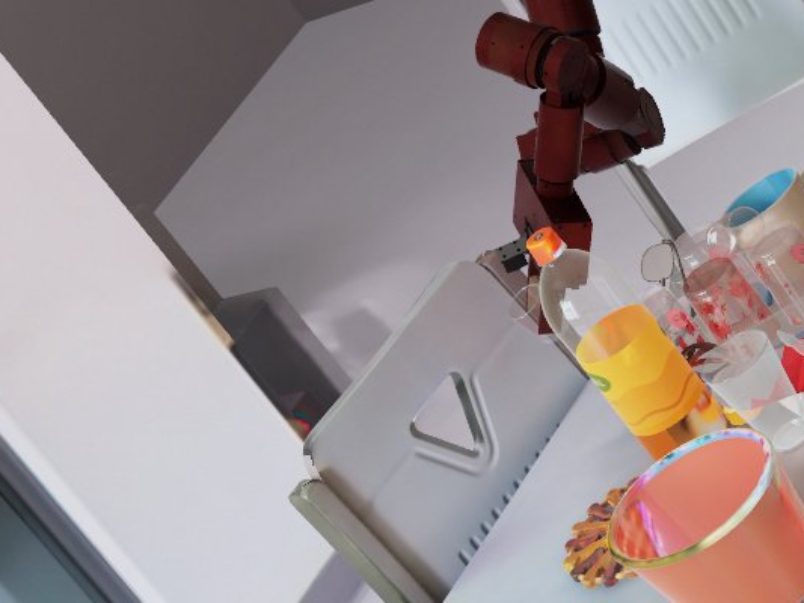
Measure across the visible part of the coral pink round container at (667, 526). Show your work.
Real span: about 15.6 cm
Opposite edges: (639, 576), (796, 494)
Apparent span = sqrt((796 - 639)^2 + (576 - 494)^2) = 177 px
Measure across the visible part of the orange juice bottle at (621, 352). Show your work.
Real span: about 8.4 cm
Opposite edges: (589, 376), (658, 325)
Apparent span = sqrt((658 - 589)^2 + (376 - 325)^2) = 86 px
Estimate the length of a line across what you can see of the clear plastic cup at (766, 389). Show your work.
Real span: about 6.0 cm
Opposite edges: (740, 416), (784, 371)
Apparent span = sqrt((784 - 740)^2 + (416 - 371)^2) = 63 px
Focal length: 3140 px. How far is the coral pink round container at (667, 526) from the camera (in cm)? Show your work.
Distance = focal length * real span / apparent span = 3140 * 15.6 / 177 = 276.7 cm
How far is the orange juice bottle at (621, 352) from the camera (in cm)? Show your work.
Distance = focal length * real span / apparent span = 3140 * 8.4 / 86 = 306.7 cm
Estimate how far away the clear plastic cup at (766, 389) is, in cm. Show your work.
Distance = focal length * real span / apparent span = 3140 * 6.0 / 63 = 299.0 cm
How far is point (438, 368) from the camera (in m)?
3.286
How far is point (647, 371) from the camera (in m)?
3.039
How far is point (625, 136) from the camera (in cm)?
338.6
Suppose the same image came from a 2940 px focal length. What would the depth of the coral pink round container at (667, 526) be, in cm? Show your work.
Distance = focal length * real span / apparent span = 2940 * 15.6 / 177 = 259.1 cm
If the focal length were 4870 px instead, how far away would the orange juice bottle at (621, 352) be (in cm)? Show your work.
Distance = focal length * real span / apparent span = 4870 * 8.4 / 86 = 475.7 cm
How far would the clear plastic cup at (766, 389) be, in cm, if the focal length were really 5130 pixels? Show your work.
Distance = focal length * real span / apparent span = 5130 * 6.0 / 63 = 488.6 cm
